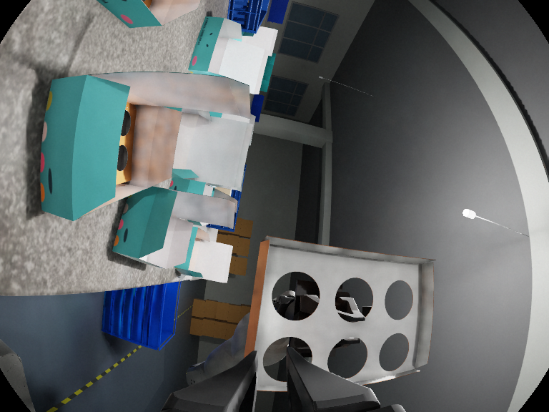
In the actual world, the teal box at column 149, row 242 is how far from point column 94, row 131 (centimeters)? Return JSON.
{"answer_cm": 25.1}
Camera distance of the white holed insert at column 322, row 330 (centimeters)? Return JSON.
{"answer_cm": 16.8}
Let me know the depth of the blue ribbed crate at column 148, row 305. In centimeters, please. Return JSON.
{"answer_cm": 116.5}
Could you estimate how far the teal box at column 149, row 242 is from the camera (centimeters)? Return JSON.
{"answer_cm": 35.5}
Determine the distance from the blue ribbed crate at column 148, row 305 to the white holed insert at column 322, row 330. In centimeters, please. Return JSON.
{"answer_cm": 142.2}
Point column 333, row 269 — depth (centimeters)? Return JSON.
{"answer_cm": 19.1}
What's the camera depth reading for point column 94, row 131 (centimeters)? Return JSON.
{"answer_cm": 15.2}
